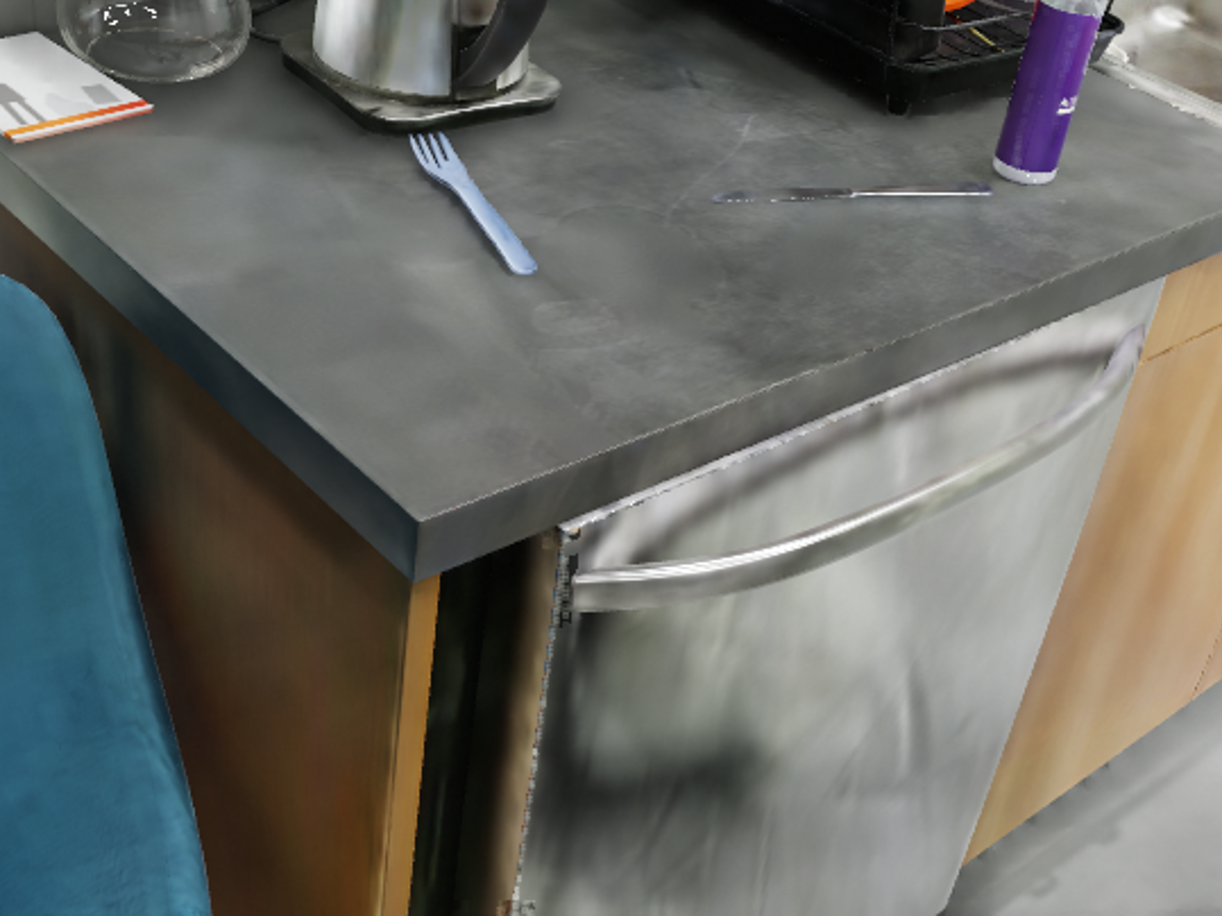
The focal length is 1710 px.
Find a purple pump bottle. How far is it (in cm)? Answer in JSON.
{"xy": [1059, 19], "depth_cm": 119.3}
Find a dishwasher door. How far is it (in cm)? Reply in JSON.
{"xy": [826, 665], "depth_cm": 119.0}
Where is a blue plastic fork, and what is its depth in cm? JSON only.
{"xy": [497, 227], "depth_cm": 107.5}
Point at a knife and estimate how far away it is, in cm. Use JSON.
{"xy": [776, 193], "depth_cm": 118.3}
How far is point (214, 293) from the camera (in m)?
0.97
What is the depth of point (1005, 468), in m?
1.10
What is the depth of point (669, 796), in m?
1.13
